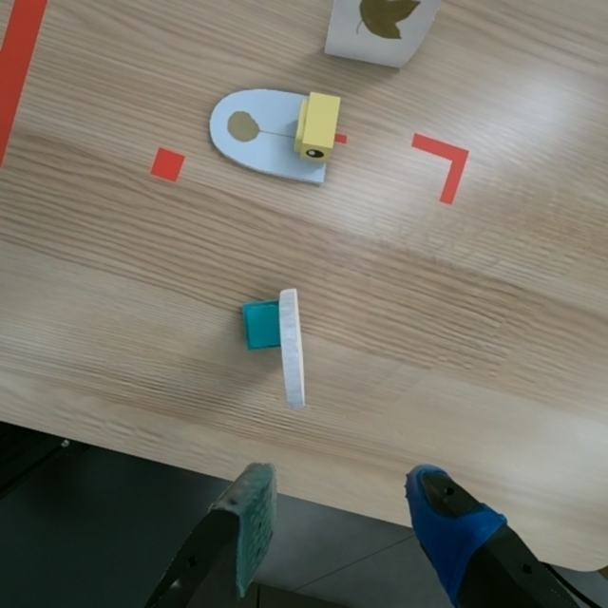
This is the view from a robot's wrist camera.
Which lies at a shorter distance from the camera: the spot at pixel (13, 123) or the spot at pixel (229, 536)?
spot at pixel (229, 536)
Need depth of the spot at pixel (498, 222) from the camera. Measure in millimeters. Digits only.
297
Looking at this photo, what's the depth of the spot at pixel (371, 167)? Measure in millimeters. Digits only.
288
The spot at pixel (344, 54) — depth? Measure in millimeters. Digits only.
279
